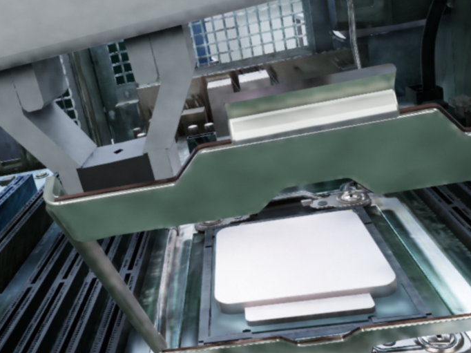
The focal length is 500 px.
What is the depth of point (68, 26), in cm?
10.9
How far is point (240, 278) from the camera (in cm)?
12.9
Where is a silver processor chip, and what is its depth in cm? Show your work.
Position in the image: (298, 285)
Endpoints: (212, 280), (388, 261)
Size in pixels = √((388 − 212)² + (280 − 261)²) = 177 px
True size ≈ 4.3 cm
Distance from the camera = focal length × true size ÷ size in pixels = 500 × 4.3 ÷ 177 = 12.1 cm
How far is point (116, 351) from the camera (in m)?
0.115
